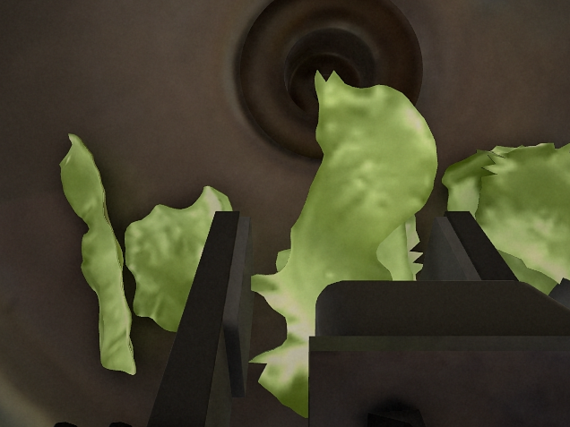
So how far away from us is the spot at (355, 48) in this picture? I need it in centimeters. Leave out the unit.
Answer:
19.8
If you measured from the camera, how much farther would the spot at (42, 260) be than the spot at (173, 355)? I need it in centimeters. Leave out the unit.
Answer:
9.6
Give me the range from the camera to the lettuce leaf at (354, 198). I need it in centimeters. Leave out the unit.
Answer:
11.0
